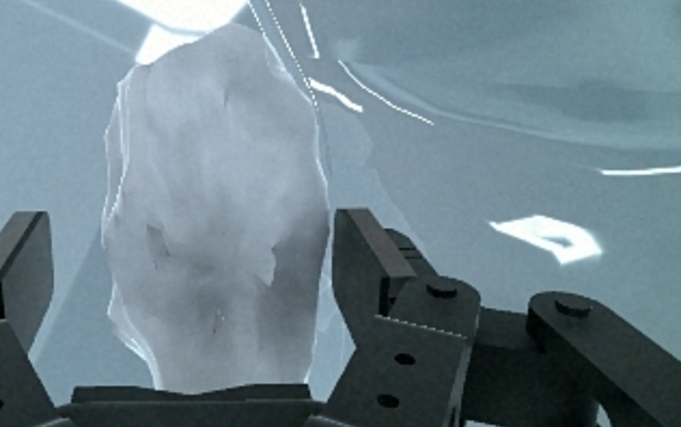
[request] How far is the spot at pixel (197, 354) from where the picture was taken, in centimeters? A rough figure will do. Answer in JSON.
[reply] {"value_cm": 13}
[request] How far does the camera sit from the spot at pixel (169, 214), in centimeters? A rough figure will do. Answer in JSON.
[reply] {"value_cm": 12}
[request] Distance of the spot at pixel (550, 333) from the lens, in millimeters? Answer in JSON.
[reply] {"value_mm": 109}
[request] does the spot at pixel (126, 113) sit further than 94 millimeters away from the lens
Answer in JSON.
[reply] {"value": true}
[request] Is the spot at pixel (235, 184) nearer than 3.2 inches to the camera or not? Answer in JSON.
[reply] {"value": false}
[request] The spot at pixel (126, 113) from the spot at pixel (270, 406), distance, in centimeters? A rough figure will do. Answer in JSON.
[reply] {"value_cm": 7}
